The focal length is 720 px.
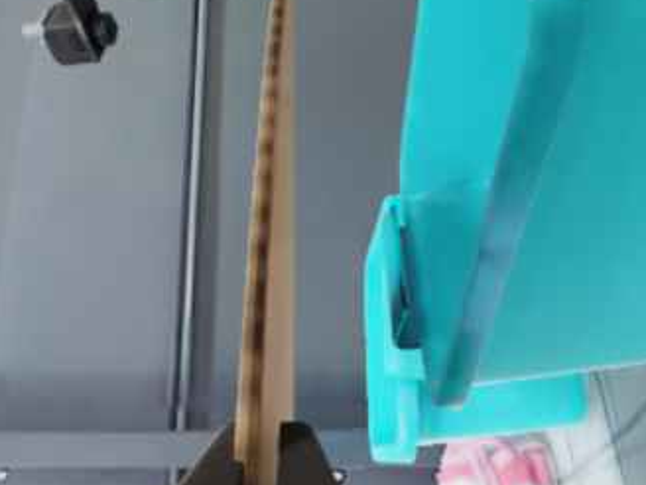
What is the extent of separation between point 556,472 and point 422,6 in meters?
0.300

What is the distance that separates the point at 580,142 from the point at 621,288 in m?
0.072

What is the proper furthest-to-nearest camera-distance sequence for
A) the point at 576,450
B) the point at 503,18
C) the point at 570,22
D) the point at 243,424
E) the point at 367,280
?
the point at 367,280 > the point at 576,450 > the point at 503,18 > the point at 570,22 > the point at 243,424

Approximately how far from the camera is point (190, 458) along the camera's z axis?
611mm

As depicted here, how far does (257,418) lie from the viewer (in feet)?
0.234

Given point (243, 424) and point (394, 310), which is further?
point (394, 310)

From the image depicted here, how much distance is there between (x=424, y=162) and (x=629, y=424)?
15.6 centimetres

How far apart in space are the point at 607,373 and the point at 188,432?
369 millimetres

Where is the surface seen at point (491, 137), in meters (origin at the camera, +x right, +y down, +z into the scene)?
(0.080, -0.050, 0.340)

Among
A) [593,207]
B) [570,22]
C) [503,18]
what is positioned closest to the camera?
[570,22]

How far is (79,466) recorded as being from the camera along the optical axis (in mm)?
607

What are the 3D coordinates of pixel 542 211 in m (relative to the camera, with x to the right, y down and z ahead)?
(0.060, -0.009, 0.197)

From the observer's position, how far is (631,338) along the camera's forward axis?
254 millimetres

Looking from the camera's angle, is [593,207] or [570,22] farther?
[593,207]

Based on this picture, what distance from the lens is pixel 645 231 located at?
0.209 m

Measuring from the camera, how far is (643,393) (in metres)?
0.332

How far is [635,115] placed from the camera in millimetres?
173

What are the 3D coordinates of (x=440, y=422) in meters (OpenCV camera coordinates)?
(0.061, 0.093, 0.382)

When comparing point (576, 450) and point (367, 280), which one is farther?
point (367, 280)

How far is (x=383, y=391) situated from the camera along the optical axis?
54.8 cm

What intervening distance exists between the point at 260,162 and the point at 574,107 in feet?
0.328

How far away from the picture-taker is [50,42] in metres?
0.363

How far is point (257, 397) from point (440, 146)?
288mm
